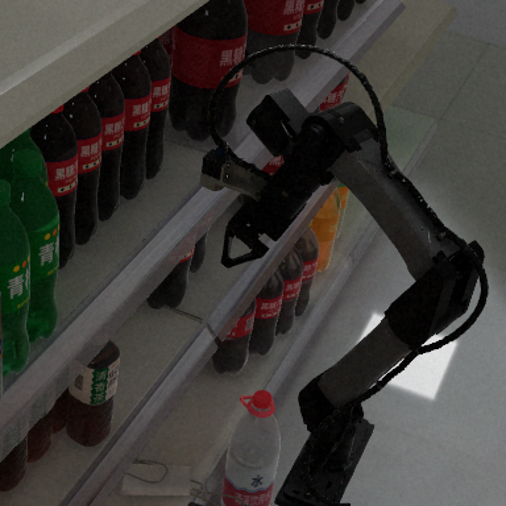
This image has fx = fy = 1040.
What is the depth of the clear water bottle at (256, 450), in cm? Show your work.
Real size ≈ 9.7 cm
Edge pixels: (229, 446), (279, 454)
Size in pixels = √((279 − 229)² + (454 − 446)²) = 51 px
Distance from the camera = focal length × real size / size in pixels = 1040 × 9.7 / 51 = 197.8 cm
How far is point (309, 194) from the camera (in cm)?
136.1
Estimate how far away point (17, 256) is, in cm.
104.5
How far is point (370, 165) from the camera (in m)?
1.265
